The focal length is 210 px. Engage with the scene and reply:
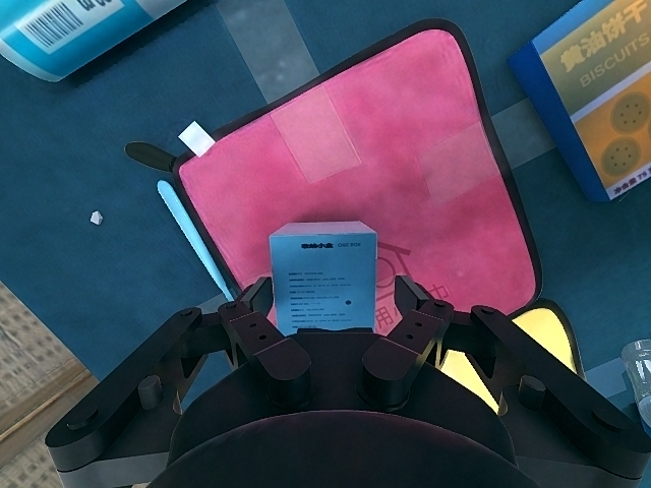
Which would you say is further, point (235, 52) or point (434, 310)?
point (235, 52)

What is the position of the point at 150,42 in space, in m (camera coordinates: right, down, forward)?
(-0.148, -0.171, 0.180)

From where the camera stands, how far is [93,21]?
0.150 metres

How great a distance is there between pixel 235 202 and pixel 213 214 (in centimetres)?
2.6

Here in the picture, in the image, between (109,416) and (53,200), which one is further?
(53,200)

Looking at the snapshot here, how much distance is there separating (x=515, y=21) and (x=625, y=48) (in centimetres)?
8.0

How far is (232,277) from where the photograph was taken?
0.221 m

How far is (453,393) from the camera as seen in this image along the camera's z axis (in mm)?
58

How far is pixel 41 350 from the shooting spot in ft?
1.325

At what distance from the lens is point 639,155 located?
177mm

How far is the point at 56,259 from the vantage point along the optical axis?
22.1cm

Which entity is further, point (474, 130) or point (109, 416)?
point (474, 130)

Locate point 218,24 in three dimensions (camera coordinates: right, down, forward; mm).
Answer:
(-90, -183, 178)

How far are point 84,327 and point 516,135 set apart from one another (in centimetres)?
48.6

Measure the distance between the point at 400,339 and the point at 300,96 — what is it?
204 millimetres

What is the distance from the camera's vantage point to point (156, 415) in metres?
0.060

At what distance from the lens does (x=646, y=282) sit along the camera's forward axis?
0.227m

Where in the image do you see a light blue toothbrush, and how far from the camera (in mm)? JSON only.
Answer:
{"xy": [193, 239], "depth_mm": 208}
